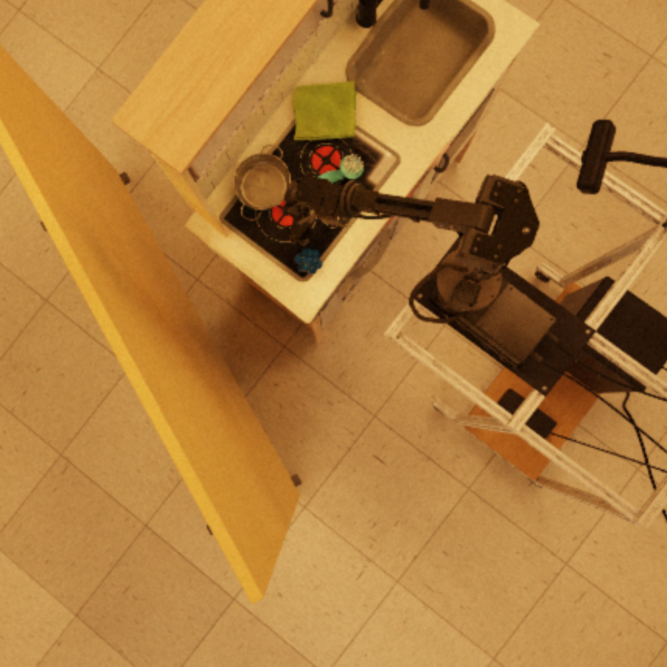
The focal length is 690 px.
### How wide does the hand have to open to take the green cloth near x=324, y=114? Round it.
approx. 0.1 meters

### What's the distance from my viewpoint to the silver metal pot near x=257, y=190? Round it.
approx. 1.2 meters

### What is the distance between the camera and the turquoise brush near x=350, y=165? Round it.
approx. 1.2 meters

